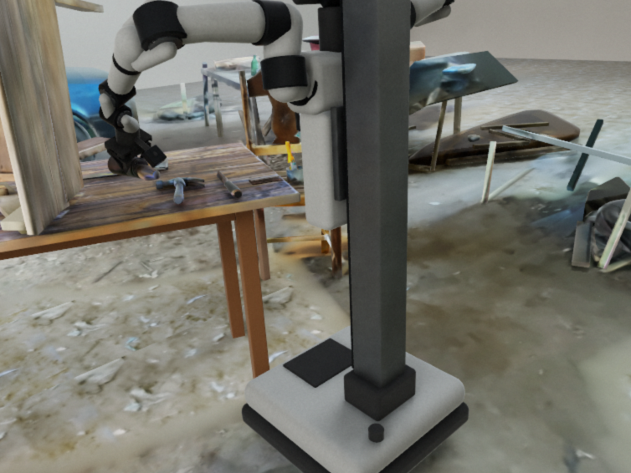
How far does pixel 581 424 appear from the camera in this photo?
5.253ft

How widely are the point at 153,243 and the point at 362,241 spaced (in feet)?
6.78

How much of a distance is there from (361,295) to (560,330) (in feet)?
3.72

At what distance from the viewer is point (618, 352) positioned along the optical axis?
191.5 centimetres

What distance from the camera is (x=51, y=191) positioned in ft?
4.13

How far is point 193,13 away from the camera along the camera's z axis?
98.1 cm

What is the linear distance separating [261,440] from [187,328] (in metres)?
0.74

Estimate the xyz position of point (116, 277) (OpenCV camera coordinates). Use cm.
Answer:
(-100.6, 20.5, 270.7)

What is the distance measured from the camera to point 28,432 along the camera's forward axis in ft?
5.58

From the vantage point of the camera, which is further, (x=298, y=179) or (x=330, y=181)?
(x=298, y=179)

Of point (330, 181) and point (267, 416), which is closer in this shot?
point (330, 181)

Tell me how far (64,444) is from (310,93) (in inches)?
51.64

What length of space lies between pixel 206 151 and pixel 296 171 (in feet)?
2.29

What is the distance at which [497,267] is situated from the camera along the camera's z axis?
2578mm

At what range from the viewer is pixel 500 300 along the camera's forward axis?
2.29 meters

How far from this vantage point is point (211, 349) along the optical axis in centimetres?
206.6

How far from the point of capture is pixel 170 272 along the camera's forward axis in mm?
2737

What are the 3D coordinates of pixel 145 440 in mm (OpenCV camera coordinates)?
(-523, 629, 1644)

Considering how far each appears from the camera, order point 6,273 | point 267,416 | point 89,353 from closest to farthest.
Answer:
point 267,416, point 89,353, point 6,273

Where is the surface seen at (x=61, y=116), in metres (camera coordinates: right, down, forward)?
(-0.636, -0.301, 1.340)

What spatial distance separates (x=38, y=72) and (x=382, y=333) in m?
1.01

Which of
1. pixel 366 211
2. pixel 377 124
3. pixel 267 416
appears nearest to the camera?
pixel 377 124

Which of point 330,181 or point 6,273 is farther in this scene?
point 6,273
